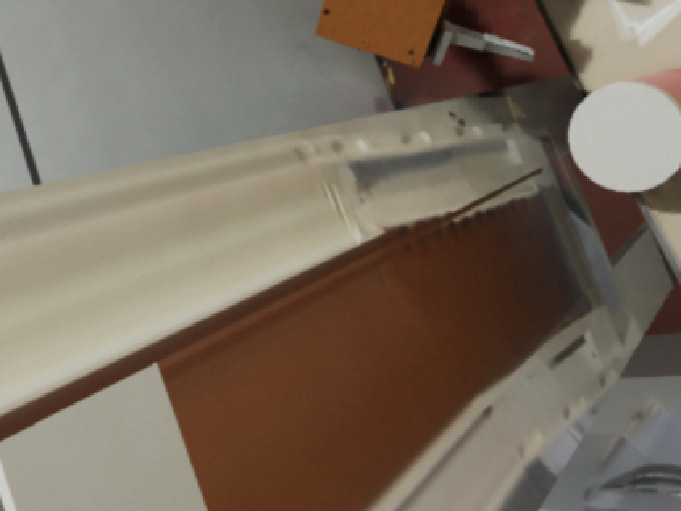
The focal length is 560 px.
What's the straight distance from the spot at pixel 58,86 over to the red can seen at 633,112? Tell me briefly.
Around 93.7 cm.
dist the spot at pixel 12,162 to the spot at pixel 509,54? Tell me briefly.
Straight line: 82.2 cm.
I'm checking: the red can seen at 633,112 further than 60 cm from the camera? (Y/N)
N
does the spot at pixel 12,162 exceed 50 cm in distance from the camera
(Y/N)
Y
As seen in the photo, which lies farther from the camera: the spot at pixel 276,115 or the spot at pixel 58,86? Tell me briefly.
That's the spot at pixel 276,115.
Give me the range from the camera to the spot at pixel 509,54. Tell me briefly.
39.5 cm or so.
